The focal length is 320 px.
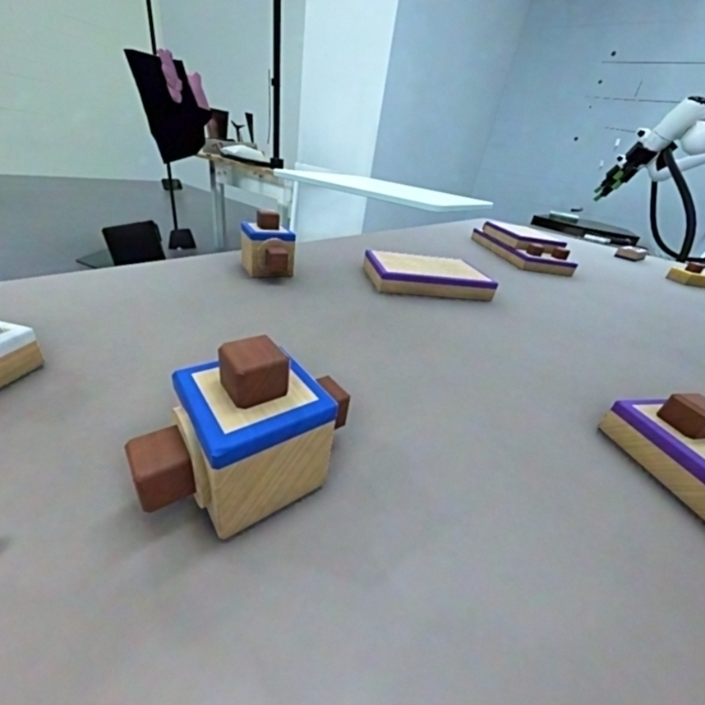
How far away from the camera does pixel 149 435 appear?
0.075 m

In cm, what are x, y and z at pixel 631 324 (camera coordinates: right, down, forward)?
(22.8, -2.3, 27.0)

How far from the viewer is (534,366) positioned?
0.182 meters

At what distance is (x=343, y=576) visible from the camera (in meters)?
0.078

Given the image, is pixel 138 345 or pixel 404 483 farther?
pixel 138 345

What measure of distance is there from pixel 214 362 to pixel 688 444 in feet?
0.523

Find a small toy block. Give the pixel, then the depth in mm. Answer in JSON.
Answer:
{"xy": [228, 410], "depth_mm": 73}

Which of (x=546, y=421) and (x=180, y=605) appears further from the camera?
(x=546, y=421)

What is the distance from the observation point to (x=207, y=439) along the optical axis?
66 millimetres

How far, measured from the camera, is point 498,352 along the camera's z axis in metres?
0.189

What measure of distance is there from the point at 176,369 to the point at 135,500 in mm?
60

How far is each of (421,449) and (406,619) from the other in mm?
51

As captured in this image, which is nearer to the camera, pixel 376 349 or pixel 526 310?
pixel 376 349

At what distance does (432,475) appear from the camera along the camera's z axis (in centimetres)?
10.8

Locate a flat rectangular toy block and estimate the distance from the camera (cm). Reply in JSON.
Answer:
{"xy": [454, 273], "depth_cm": 26.1}

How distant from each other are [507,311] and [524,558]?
199 millimetres

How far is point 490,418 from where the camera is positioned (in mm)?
137

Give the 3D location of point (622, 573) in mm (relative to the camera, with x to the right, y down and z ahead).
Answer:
(73, 59, 90)

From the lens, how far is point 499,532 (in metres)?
0.094
